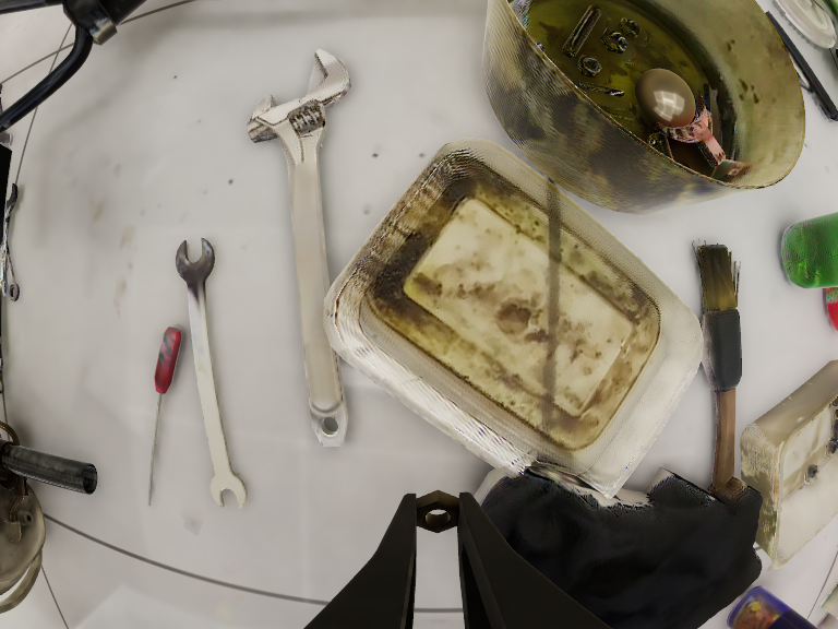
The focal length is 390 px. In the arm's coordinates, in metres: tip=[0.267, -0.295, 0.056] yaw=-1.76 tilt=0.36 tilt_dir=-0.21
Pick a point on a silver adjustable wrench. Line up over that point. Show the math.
Silver adjustable wrench: pixel (306, 140)
Where the gripper would land: (428, 427)
Error right in the image ≈ -0.064 m
Error up in the image ≈ 0.149 m
Image right, in the arm's axes = (cos(yaw), sin(yaw)) = (cos(-1.76), sin(-1.76)) = (-0.188, -0.982)
Image up, in the arm's axes = (-sin(yaw), cos(yaw)) = (0.982, -0.188)
Move = error right × image right + error up × image up = -0.064 × (-0.188, -0.982) + 0.149 × (0.982, -0.188) = (0.158, 0.035) m
Goal = tip + move = (0.267, -0.295) + (0.158, 0.035) = (0.425, -0.260) m
Length of the move = √(0.158² + 0.035²) = 0.162 m
Lined up before the move (within 0.02 m)? 0.162 ≥ 0.02, so no
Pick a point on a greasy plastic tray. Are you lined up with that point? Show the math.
Greasy plastic tray: pixel (588, 323)
Where the gripper would land: (428, 427)
Error right in the image ≈ 0.084 m
Error up in the image ≈ 0.053 m
Image right, in the arm's axes = (cos(yaw), sin(yaw)) = (cos(-1.76), sin(-1.76)) = (-0.188, -0.982)
Image up, in the arm's axes = (-sin(yaw), cos(yaw)) = (0.982, -0.188)
Move = error right × image right + error up × image up = 0.084 × (-0.188, -0.982) + 0.053 × (0.982, -0.188) = (0.036, -0.092) m
Goal = tip + move = (0.267, -0.295) + (0.036, -0.092) = (0.303, -0.387) m
Length of the move = √(0.036² + (-0.092)²) = 0.099 m
Lined up (within 0.02 m)? 0.099 ≥ 0.02, so no
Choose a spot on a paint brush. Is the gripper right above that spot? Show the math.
Paint brush: pixel (718, 306)
Where the gripper would land: (428, 427)
Error right in the image ≈ 0.172 m
Error up in the image ≈ 0.061 m
Image right, in the arm's axes = (cos(yaw), sin(yaw)) = (cos(-1.76), sin(-1.76)) = (-0.188, -0.982)
Image up, in the arm's axes = (-sin(yaw), cos(yaw)) = (0.982, -0.188)
Move = error right × image right + error up × image up = 0.172 × (-0.188, -0.982) + 0.061 × (0.982, -0.188) = (0.028, -0.180) m
Goal = tip + move = (0.267, -0.295) + (0.028, -0.180) = (0.295, -0.475) m
Length of the move = √(0.028² + (-0.180)²) = 0.182 m
Lined up (within 0.02 m)? 0.182 ≥ 0.02, so no
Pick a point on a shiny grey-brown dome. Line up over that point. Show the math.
Shiny grey-brown dome: pixel (671, 120)
Where the gripper would land: (428, 427)
Error right in the image ≈ 0.140 m
Error up in the image ≈ 0.168 m
Image right, in the arm's axes = (cos(yaw), sin(yaw)) = (cos(-1.76), sin(-1.76)) = (-0.188, -0.982)
Image up, in the arm's axes = (-sin(yaw), cos(yaw)) = (0.982, -0.188)
Move = error right × image right + error up × image up = 0.140 × (-0.188, -0.982) + 0.168 × (0.982, -0.188) = (0.139, -0.169) m
Goal = tip + move = (0.267, -0.295) + (0.139, -0.169) = (0.406, -0.464) m
Length of the move = √(0.139² + (-0.169)²) = 0.219 m
Lined up before the move (within 0.02 m)? 0.219 ≥ 0.02, so no
